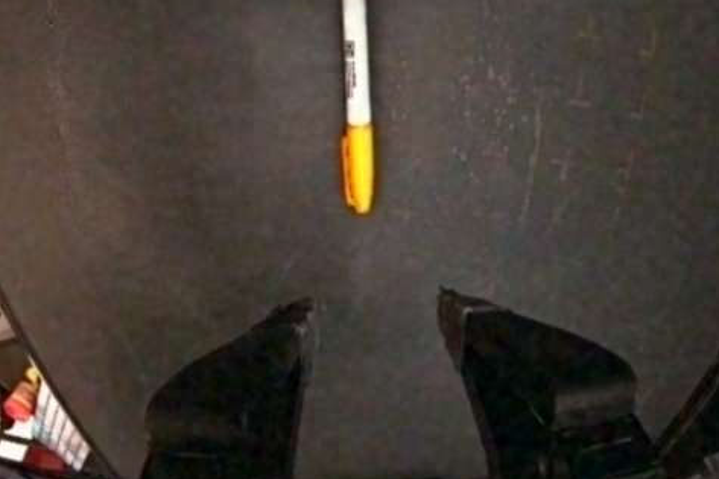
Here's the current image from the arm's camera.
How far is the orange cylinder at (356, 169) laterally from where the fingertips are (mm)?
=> left by 4
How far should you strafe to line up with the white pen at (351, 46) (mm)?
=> left by 6
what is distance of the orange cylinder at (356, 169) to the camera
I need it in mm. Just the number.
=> 222
